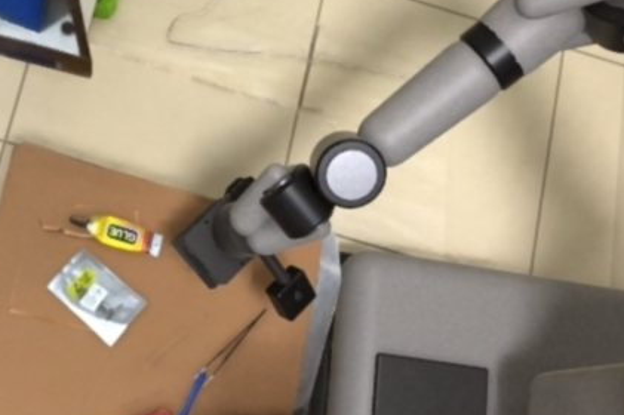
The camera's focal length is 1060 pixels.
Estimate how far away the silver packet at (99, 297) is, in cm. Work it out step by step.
True size ≈ 9.9 cm
Endpoints: (64, 266), (129, 324)
Size in pixels = √((129 - 64)² + (324 - 266)²) = 87 px
Distance from the camera = focal length · true size / size in pixels = 1060 · 9.9 / 87 = 120.6 cm
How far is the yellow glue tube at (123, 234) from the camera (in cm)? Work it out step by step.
True size ≈ 9.2 cm
Endpoints: (86, 222), (160, 247)
Size in pixels = √((160 - 86)² + (247 - 222)²) = 78 px
Distance from the camera = focal length · true size / size in pixels = 1060 · 9.2 / 78 = 125.0 cm
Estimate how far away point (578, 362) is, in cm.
137.2
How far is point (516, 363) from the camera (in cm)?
135.6
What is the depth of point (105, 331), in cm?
120.7
